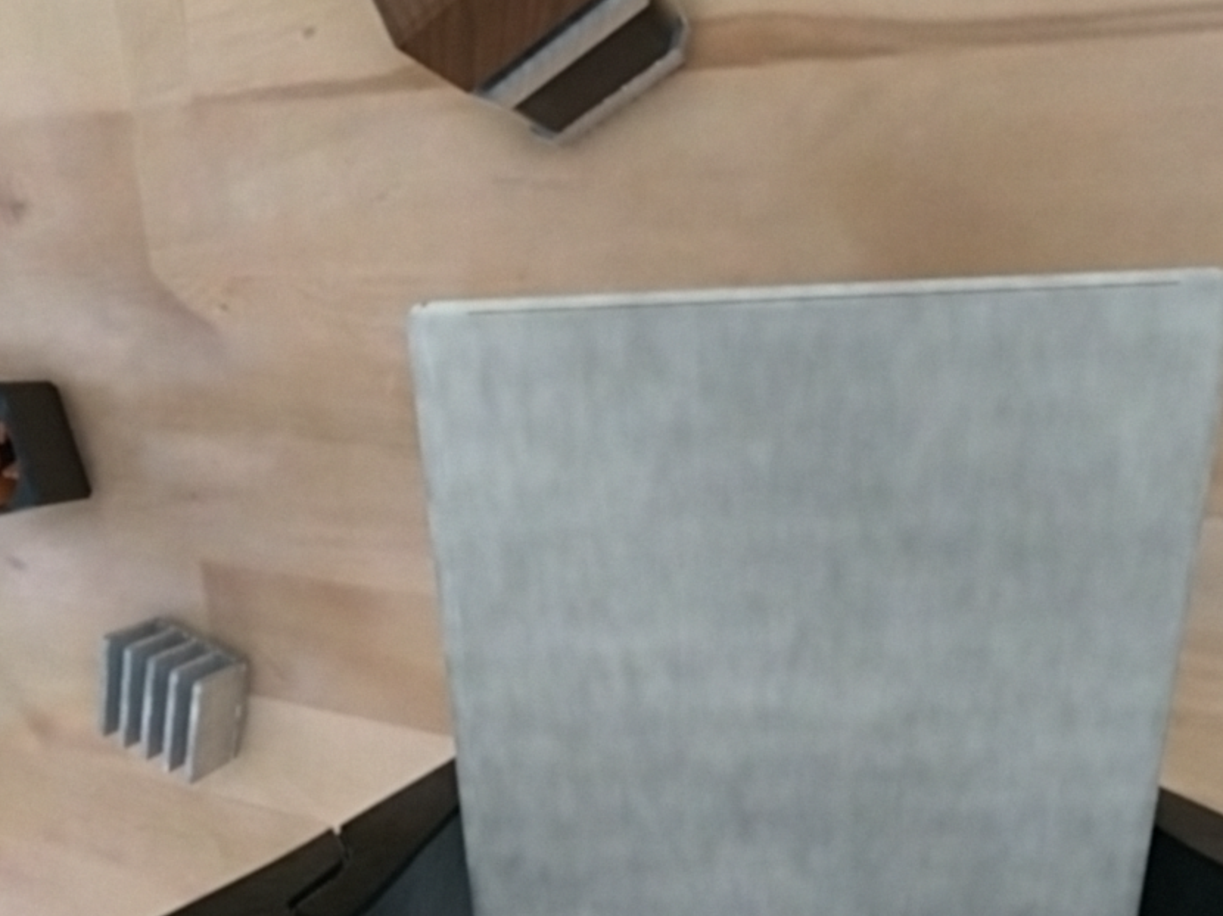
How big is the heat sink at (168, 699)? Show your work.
True size ~ 4.6 cm
Opposite edges: (140, 757), (200, 636)
Size in the image = sqrt((200 - 140)**2 + (757 - 636)**2) = 135 px
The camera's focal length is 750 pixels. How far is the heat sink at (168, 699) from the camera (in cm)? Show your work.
Depth = focal length * true size / size in the image = 750 * 4.6 / 135 = 25.6 cm
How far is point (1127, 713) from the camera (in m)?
0.06
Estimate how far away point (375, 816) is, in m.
0.08
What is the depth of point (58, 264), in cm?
24.6
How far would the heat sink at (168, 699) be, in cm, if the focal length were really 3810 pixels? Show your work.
Depth = focal length * true size / size in the image = 3810 * 4.6 / 135 = 129.8 cm
